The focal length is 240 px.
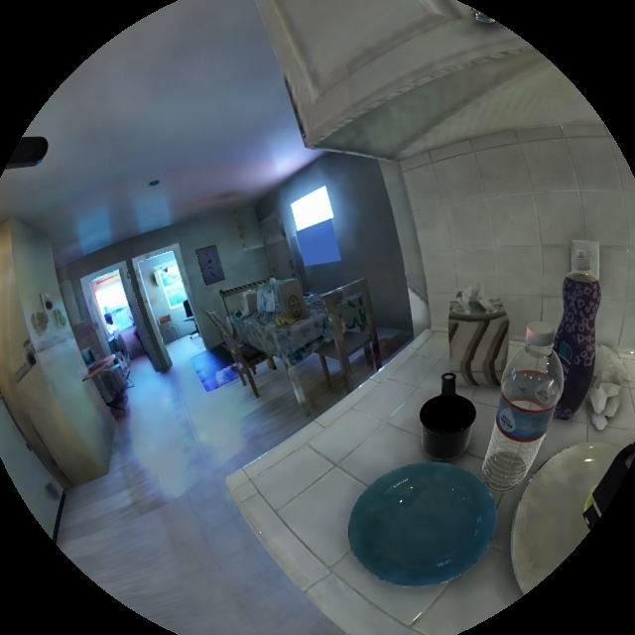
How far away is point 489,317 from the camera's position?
0.320 metres

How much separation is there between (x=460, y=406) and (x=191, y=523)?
62.05 inches

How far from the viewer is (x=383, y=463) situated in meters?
0.280

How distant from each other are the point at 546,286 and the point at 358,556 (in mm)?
577

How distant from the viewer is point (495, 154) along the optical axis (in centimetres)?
32.2

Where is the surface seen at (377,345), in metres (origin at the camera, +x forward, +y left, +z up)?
(1.842, -0.475, -0.224)

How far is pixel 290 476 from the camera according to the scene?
29.5cm

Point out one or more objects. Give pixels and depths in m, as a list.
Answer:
- blue bowl [390, 531]: 0.174 m
- black container [444, 411]: 0.298 m
- clear water bottle [534, 386]: 0.128 m

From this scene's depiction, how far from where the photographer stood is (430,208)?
50.6cm

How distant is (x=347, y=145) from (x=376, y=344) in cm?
161.2

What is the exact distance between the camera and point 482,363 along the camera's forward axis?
1.118ft

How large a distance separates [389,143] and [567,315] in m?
0.437

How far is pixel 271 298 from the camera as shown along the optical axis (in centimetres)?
190.7

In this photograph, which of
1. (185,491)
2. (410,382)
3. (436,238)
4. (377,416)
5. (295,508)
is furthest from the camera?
(185,491)

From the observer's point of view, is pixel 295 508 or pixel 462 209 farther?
pixel 462 209

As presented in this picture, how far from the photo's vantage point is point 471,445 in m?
0.251

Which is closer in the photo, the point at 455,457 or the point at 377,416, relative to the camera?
the point at 455,457

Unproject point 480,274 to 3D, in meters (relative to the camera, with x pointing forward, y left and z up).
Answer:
(0.469, -0.387, 0.102)
